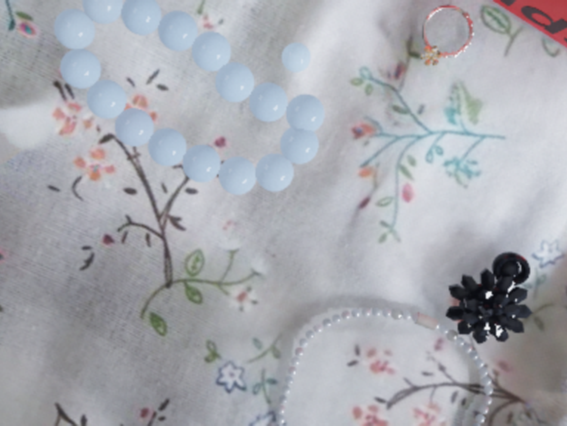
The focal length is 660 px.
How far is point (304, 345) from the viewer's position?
197mm

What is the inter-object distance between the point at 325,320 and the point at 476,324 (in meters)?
0.044

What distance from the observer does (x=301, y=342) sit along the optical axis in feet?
0.645

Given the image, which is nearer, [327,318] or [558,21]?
[558,21]

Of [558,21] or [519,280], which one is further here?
[519,280]

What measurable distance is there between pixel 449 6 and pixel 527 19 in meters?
0.022

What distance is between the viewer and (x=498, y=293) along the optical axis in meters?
0.190

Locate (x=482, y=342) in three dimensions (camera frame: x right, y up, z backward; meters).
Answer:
(0.060, -0.039, -0.198)

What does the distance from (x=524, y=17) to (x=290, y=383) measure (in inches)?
4.96

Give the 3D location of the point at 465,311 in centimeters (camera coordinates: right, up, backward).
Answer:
(5.4, -2.9, -19.3)

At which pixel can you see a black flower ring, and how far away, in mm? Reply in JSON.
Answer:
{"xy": [479, 315], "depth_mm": 191}

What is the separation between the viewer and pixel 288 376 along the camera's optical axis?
198 millimetres

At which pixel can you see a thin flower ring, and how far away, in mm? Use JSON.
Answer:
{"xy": [433, 53], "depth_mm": 189}

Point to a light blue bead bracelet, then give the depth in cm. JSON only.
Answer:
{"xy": [207, 56], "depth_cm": 18.3}

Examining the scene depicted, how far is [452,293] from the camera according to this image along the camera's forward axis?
195 mm

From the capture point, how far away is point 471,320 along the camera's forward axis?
0.192 m

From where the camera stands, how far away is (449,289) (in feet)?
0.638

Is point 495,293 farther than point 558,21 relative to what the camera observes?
Yes

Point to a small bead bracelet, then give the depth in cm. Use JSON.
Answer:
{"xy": [434, 324], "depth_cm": 19.7}

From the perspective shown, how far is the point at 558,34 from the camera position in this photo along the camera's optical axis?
0.598ft
